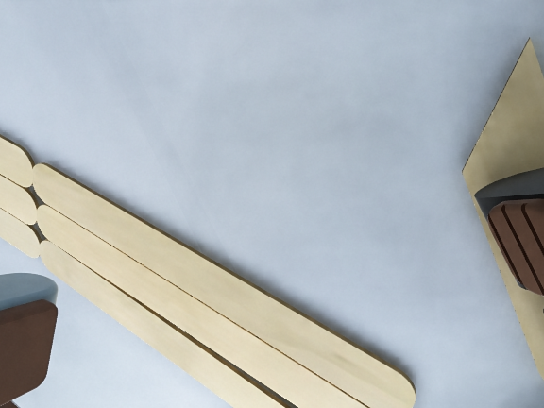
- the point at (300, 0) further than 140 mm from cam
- nope
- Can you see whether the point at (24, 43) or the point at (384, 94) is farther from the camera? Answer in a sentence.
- Checking the point at (24, 43) against the point at (384, 94), the farther from the camera turns out to be the point at (24, 43).
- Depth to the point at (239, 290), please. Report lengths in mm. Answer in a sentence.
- The z-distance from the camera to the point at (239, 290) is 124 mm.
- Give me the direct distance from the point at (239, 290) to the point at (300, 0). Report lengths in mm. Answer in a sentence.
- As the crow flies, the point at (239, 290) to the point at (300, 0) is 81 mm.
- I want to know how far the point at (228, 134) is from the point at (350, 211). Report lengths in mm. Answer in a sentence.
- Measured in 3D, the distance from the point at (228, 134) to the point at (350, 211) is 38 mm.
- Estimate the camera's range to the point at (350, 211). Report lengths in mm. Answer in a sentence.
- The distance between the camera and the point at (350, 211) comes out to 102 mm.
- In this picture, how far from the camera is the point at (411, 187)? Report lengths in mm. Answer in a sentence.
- In this image, the depth of the point at (411, 187) is roughly 94 mm.
